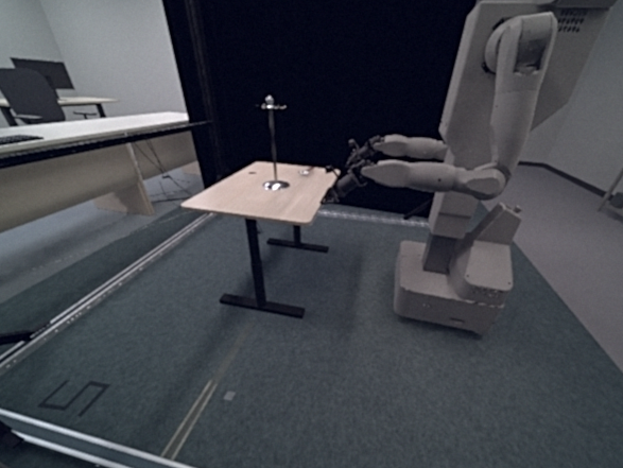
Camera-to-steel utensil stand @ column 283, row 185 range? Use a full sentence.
Measured from the camera, the steel utensil stand @ column 283, row 185 is 1.39 meters away.
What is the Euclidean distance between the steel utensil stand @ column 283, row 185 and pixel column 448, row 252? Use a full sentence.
The segment joining the steel utensil stand @ column 283, row 185 and pixel column 448, row 252 has a length of 0.95 meters.
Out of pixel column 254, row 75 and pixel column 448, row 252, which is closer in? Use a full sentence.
From the camera's viewpoint, the closer of pixel column 254, row 75 and pixel column 448, row 252 is pixel column 448, row 252.
